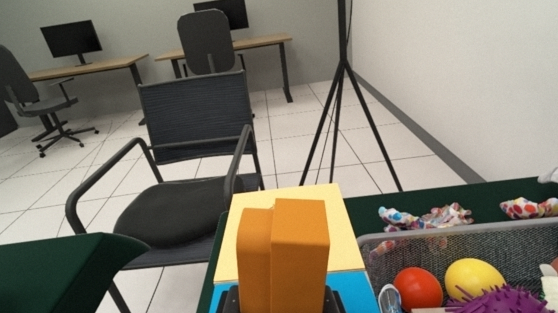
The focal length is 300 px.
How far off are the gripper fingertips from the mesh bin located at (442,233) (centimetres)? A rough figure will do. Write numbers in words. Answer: twenty-eight centimetres
